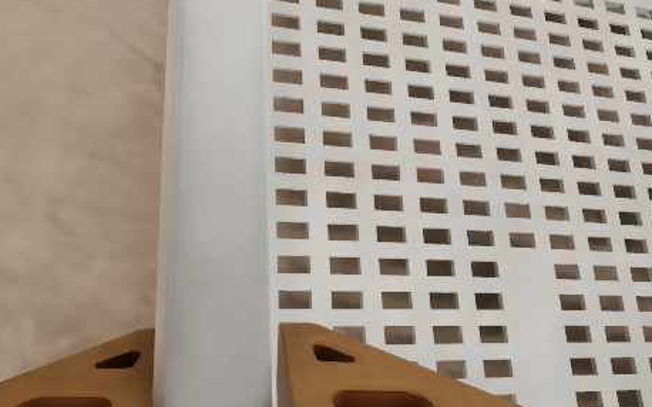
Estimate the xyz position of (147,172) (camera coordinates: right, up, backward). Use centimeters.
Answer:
(-6.1, 1.1, -21.5)

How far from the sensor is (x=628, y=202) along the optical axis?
0.246 meters

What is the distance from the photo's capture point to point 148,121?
0.714ft

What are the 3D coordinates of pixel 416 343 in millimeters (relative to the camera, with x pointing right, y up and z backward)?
(24, -38, -198)

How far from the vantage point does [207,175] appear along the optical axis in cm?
7.6

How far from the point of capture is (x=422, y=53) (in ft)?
0.728

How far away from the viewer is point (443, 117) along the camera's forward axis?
22.0 centimetres

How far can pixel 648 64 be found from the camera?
0.268 metres

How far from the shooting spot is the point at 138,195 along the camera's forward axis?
0.699 feet

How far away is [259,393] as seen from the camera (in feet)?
0.245

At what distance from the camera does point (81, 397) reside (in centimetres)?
7.4
